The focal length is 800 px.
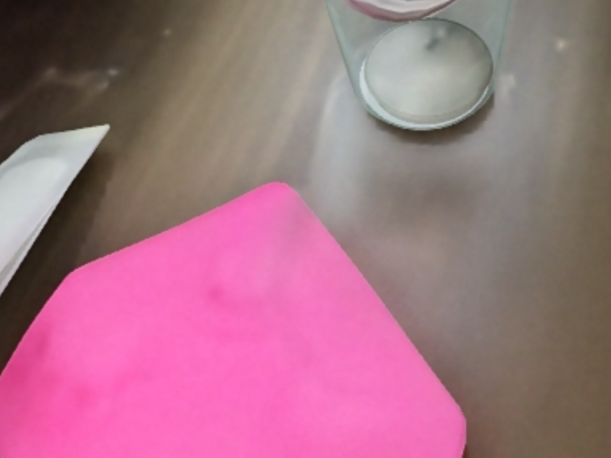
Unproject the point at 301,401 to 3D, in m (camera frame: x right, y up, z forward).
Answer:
(-0.001, -0.034, 0.157)

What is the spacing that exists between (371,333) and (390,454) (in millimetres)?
24

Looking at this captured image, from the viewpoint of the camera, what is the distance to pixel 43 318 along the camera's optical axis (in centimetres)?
17.5

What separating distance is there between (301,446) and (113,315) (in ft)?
0.165

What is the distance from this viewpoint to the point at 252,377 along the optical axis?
0.161 m

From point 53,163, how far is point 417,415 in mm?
108

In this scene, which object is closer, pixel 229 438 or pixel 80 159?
pixel 229 438

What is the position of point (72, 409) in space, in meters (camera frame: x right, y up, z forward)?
(-0.047, -0.036, 0.165)

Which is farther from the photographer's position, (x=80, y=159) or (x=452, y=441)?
(x=80, y=159)

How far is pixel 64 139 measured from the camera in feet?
0.675

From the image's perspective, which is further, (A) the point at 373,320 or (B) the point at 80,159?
(B) the point at 80,159

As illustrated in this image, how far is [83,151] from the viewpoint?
0.196 metres

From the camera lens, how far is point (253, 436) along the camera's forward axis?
6.11 inches

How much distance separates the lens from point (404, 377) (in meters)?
0.155

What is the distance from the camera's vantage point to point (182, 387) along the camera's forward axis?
0.534 ft

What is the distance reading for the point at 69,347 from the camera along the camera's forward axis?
0.171m

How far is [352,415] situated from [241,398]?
0.074 ft
